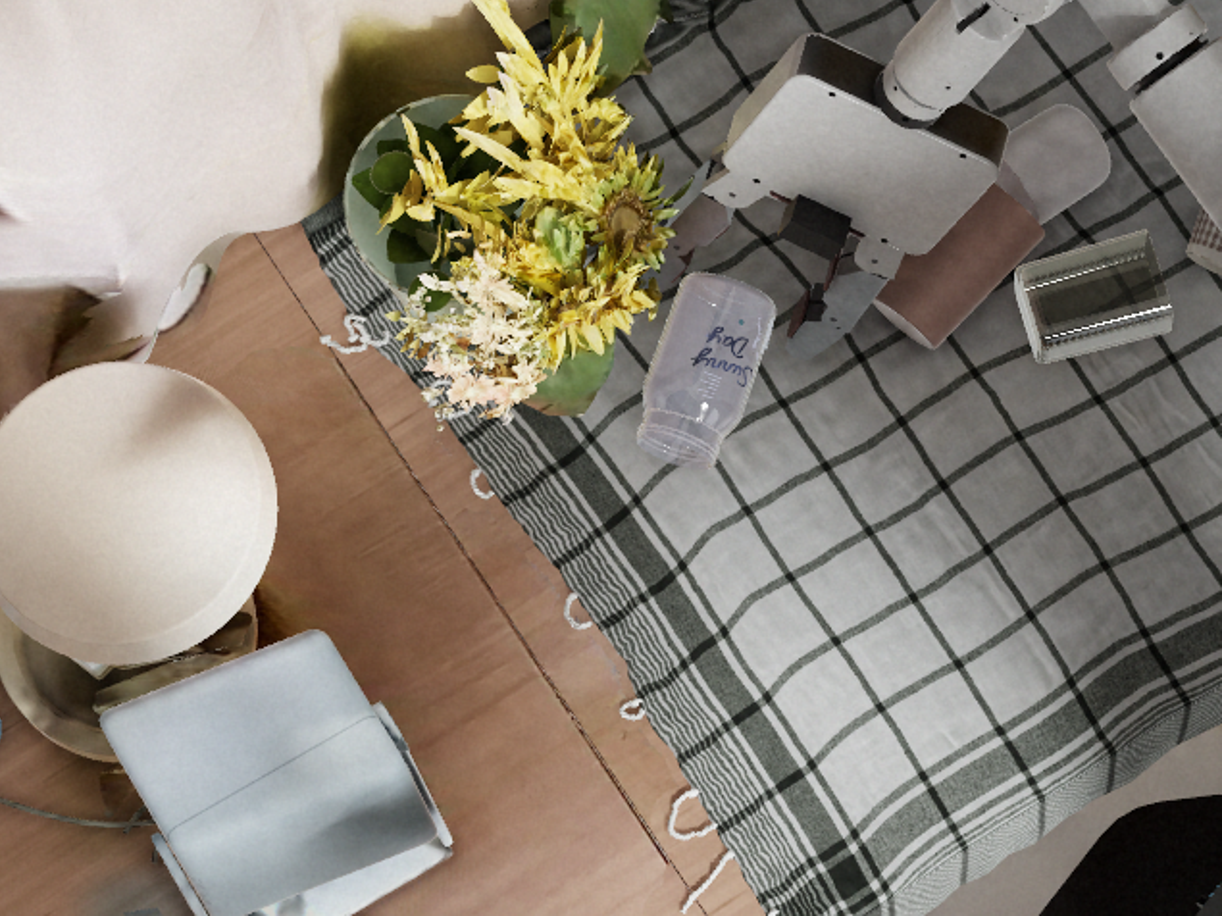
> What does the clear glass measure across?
0.10 metres
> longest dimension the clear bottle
0.14 metres
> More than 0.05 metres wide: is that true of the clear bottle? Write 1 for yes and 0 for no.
1
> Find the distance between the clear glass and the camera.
4.02 metres
